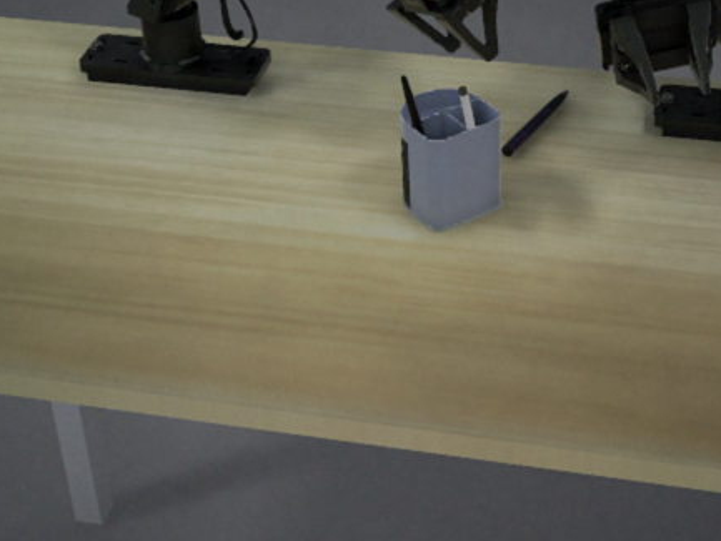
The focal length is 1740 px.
The z-distance from the camera to the surface at (x=177, y=87) is 1.87 m.
Between the surface at (x=646, y=59) and the surface at (x=154, y=34), the greater distance from the camera belongs to the surface at (x=154, y=34).
Measured in 3D, the distance from the surface at (x=646, y=59) to the surface at (x=470, y=192) is 0.25 m.
Between the dark blue pen located at (x=546, y=114) and the surface at (x=177, y=87), the distance is 0.40 m.
The estimated depth of the surface at (x=452, y=107) from the camera is 1.65 m.
In this image, the depth of the surface at (x=470, y=192) is roughly 1.62 m.
In camera coordinates, the dark blue pen located at (x=546, y=114) has a depth of 1.77 m.
